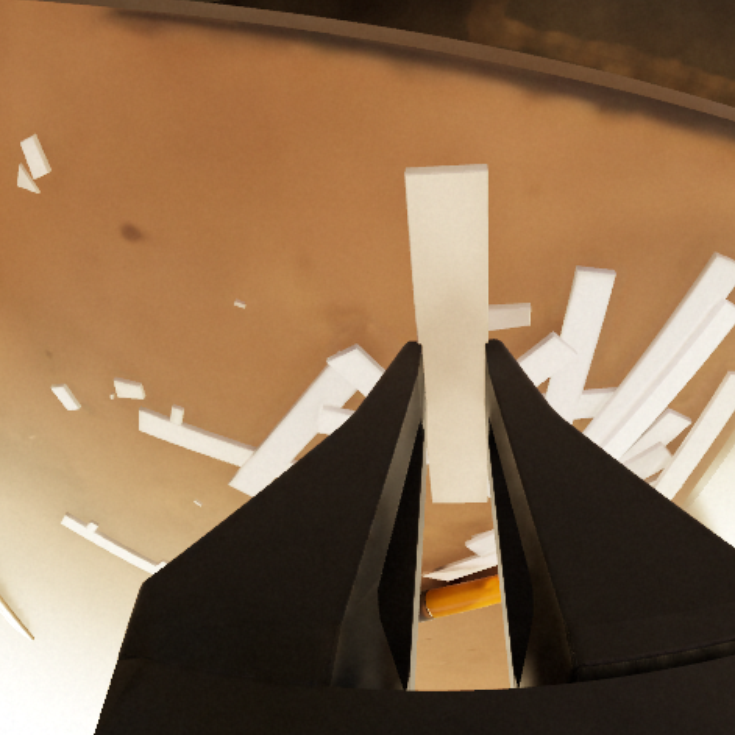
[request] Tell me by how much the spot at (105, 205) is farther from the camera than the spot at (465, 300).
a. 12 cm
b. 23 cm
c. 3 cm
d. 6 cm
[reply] d.
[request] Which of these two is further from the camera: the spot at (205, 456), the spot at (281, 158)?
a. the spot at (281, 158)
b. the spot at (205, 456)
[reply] b.
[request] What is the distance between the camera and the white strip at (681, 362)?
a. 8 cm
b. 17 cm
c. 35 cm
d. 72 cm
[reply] b.
